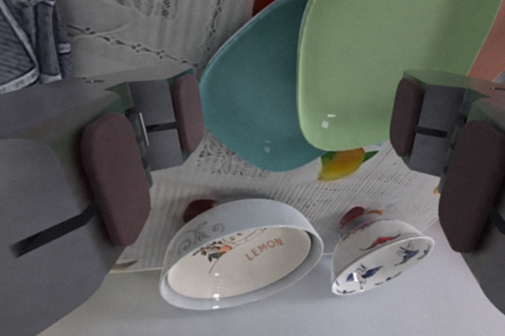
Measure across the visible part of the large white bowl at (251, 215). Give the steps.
Physical size ≈ 16.8 cm
Edge pixels: (160, 275), (314, 229)
Size in pixels = √((314 - 160)² + (275 - 229)²) = 161 px
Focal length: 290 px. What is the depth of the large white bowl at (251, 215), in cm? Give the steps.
Distance from the camera = focal length × physical size / size in pixels = 290 × 16.8 / 161 = 30.3 cm
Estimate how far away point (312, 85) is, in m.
0.228
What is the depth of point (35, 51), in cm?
15.9
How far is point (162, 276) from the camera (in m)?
0.301
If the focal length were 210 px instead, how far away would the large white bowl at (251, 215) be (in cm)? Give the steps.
Distance from the camera = focal length × physical size / size in pixels = 210 × 16.8 / 161 = 21.9 cm
